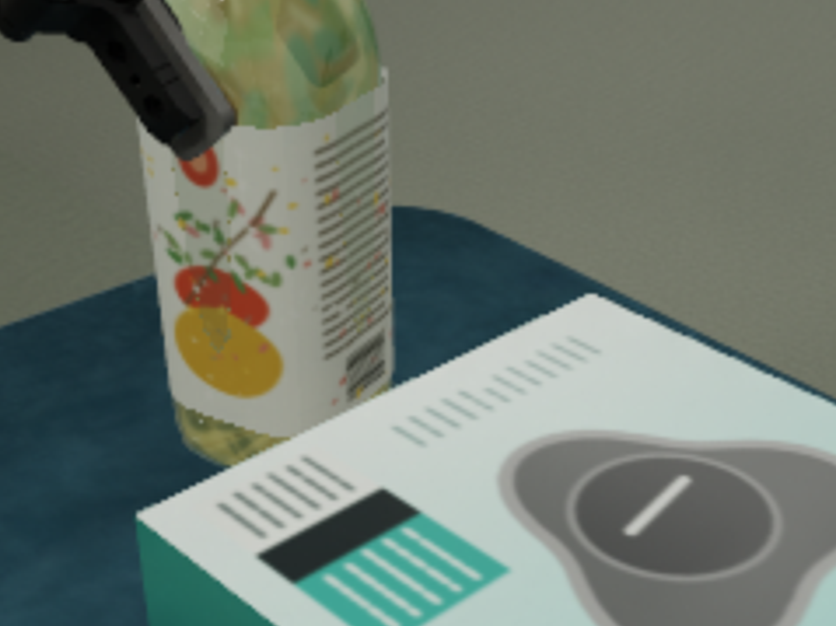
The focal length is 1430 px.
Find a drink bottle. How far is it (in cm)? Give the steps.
Pixel: (306, 225)
Edge pixels: (146, 207), (391, 196)
Apparent span = √((391 - 146)² + (207 - 196)²) = 245 px
Physical span ≈ 6.9 cm
Distance = focal length · physical span / apparent span = 1430 · 6.9 / 245 = 40.3 cm
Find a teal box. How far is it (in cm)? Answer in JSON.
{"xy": [533, 561], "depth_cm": 32.9}
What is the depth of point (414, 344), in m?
0.599
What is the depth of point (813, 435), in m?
0.372
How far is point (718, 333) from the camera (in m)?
2.054
